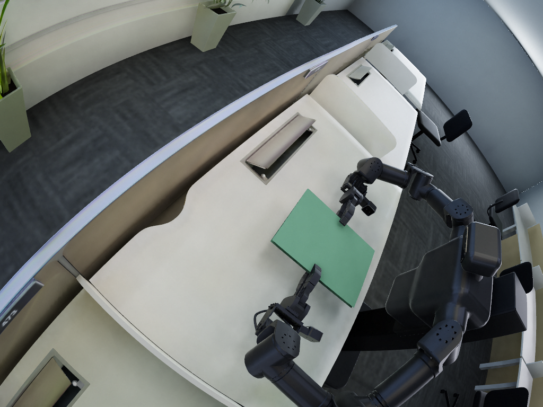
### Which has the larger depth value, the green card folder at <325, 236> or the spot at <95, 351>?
the green card folder at <325, 236>

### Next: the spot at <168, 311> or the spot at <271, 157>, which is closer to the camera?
the spot at <168, 311>

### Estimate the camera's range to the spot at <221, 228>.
roughly 35.0 inches

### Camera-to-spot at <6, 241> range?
roughly 39.8 inches

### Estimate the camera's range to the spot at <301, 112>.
roughly 53.3 inches

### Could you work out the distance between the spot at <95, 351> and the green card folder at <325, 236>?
roughly 31.0 inches

